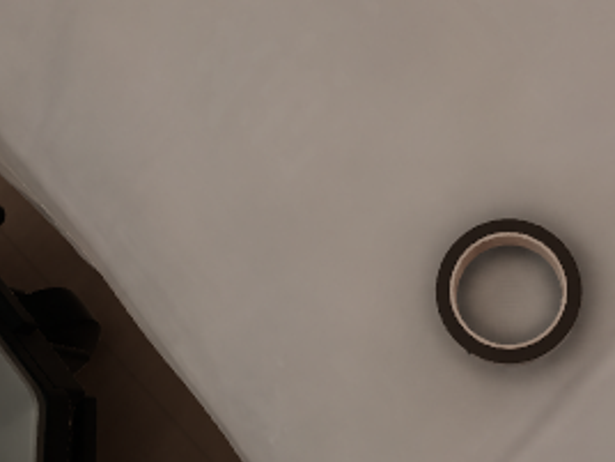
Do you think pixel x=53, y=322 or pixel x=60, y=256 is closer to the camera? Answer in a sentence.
Comparing pixel x=53, y=322 with pixel x=60, y=256, the nearer to the camera is pixel x=53, y=322.
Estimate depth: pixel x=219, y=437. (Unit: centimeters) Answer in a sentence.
Pixel x=219, y=437 sits 92.0 cm from the camera.
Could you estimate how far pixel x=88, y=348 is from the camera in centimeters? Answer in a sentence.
The z-distance from the camera to pixel x=88, y=348 is 91.9 cm.
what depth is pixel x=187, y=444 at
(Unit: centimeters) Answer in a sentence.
From the look of it, pixel x=187, y=444 is 92.6 cm from the camera.
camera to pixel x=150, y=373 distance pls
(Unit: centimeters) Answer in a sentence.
Looking through the camera, pixel x=150, y=373 is about 95.2 cm away.
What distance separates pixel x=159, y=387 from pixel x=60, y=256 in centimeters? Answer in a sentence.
The 3D distance between pixel x=159, y=387 and pixel x=60, y=256 comes to 18.1 cm.
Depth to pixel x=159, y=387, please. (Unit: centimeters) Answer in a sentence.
From the viewpoint of this photo, pixel x=159, y=387 is 94.7 cm away.
